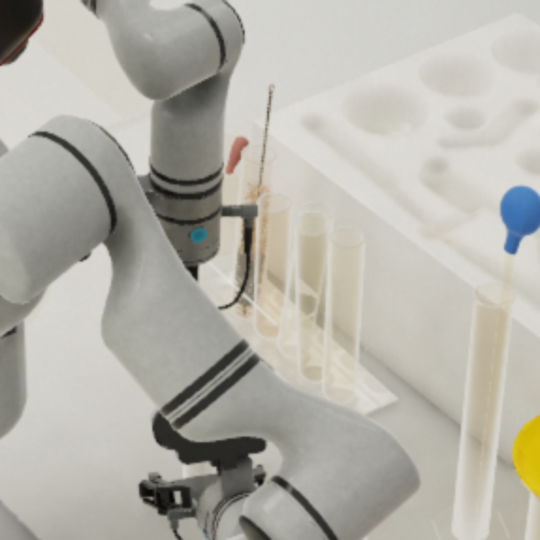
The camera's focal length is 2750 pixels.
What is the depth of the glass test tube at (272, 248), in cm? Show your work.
Physical size ≈ 9.5 cm
Endpoints: (271, 297), (274, 192)
Size in the image = √((274 − 271)² + (297 − 192)²) = 105 px
Distance = focal length × physical size / size in the image = 2750 × 9.5 / 105 = 248.8 cm
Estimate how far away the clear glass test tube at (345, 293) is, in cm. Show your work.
Physical size ≈ 3.1 cm
Endpoints: (325, 292), (362, 294)
Size in the image = √((362 − 325)² + (294 − 292)²) = 37 px
Distance = focal length × physical size / size in the image = 2750 × 3.1 / 37 = 230.4 cm
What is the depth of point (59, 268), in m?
1.697
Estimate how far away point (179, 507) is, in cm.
220.2
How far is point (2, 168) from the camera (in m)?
1.692
